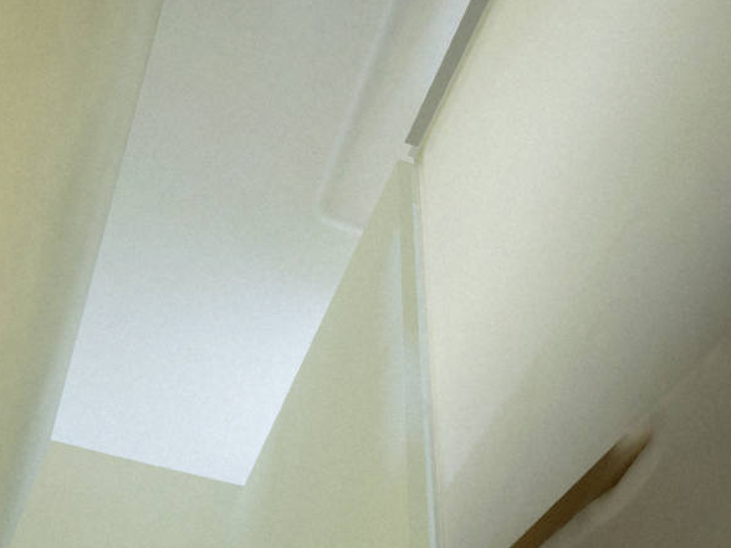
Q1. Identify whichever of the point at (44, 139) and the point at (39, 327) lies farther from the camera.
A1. The point at (39, 327).

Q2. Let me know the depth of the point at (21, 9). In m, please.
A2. Around 0.399 metres.

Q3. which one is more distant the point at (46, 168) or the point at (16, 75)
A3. The point at (46, 168).

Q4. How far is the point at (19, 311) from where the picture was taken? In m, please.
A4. Around 0.683 metres.

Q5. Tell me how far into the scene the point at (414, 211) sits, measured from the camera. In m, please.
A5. Around 1.038 metres.

